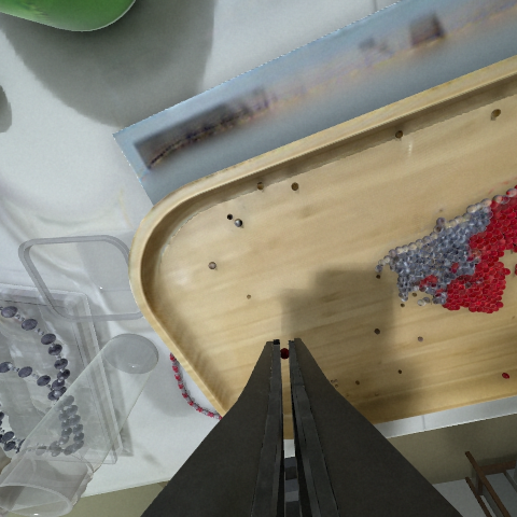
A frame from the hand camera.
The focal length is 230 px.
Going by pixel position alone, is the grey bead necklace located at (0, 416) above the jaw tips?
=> No.
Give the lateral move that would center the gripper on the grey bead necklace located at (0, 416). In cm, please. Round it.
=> Left: 25cm.
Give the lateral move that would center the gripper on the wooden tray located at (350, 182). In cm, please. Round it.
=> Right: 3cm.
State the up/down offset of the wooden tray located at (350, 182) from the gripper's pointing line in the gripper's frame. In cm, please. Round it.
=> Up: 6cm.
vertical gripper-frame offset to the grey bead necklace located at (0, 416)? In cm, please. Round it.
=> Down: 14cm.
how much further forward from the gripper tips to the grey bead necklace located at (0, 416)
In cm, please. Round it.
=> 6cm.
